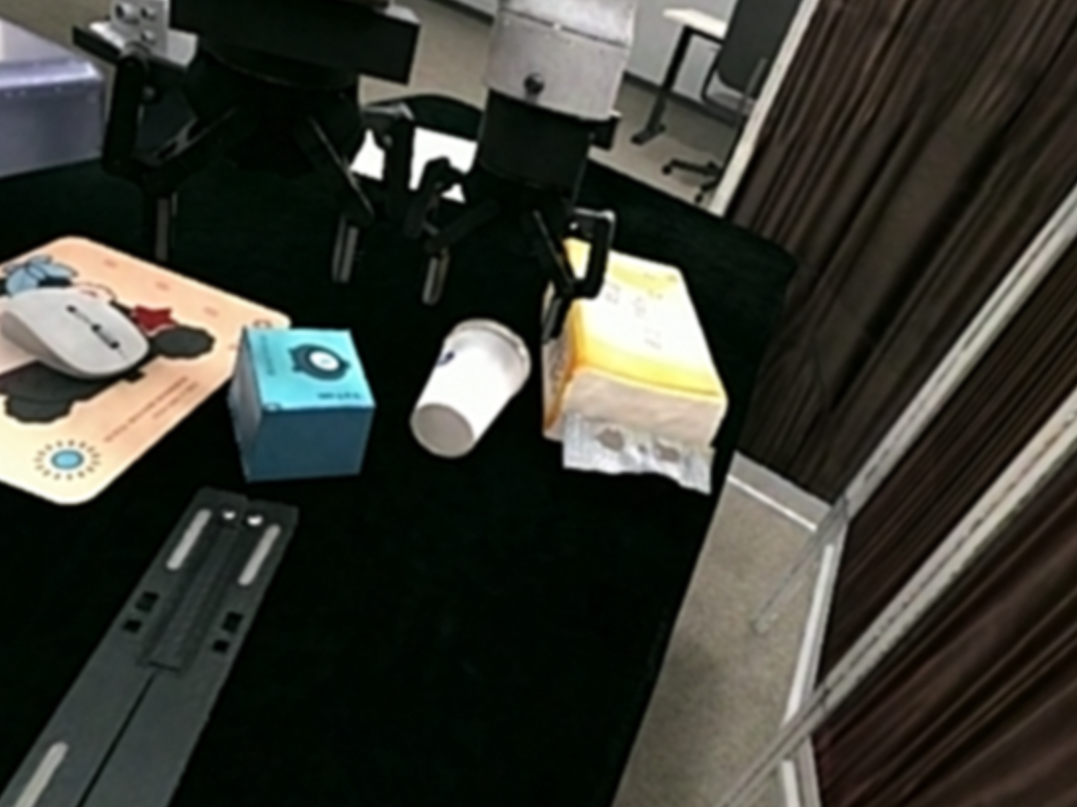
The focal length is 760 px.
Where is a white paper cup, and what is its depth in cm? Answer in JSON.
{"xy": [438, 422], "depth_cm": 55.9}
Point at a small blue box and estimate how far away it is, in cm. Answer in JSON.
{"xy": [278, 402], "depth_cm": 47.2}
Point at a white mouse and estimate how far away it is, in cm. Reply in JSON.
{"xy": [77, 337], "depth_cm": 52.0}
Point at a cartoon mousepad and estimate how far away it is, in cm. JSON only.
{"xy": [193, 329], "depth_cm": 60.3}
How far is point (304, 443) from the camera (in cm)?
49.4
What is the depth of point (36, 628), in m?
0.376
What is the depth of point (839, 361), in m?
1.328
